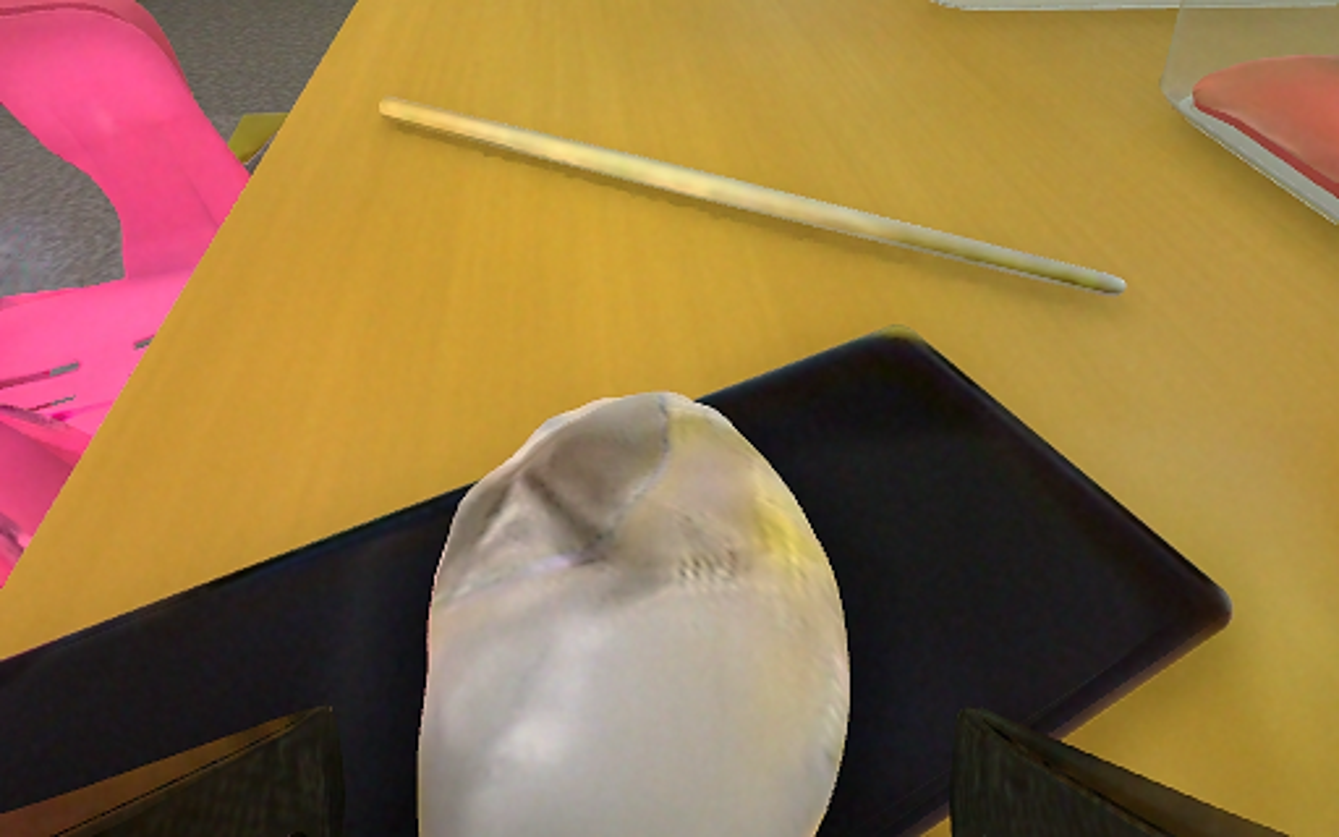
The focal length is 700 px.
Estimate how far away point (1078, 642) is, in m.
0.095
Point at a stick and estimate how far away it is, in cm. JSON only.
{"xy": [924, 239], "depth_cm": 17.5}
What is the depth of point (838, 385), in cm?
13.0
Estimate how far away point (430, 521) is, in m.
0.109
